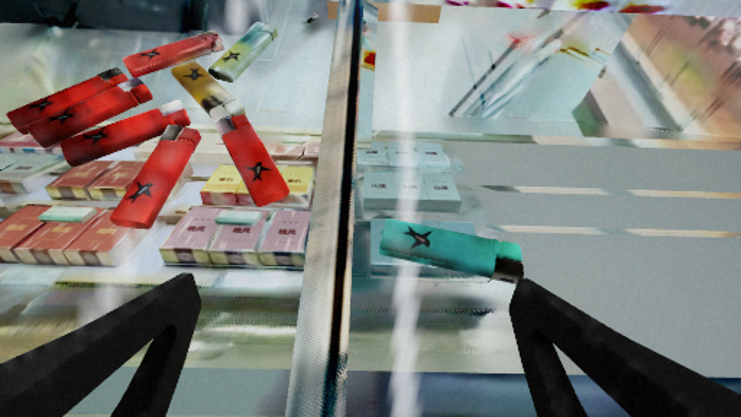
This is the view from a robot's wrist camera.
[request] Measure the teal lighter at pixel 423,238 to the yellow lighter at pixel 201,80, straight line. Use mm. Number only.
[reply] 215
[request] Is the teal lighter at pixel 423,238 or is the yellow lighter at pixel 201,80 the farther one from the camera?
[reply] yellow lighter
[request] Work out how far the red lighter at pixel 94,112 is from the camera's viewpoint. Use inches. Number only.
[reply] 9.9
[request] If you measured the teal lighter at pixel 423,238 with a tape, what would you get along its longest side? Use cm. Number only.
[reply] 8.0
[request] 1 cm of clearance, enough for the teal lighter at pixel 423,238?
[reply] nope
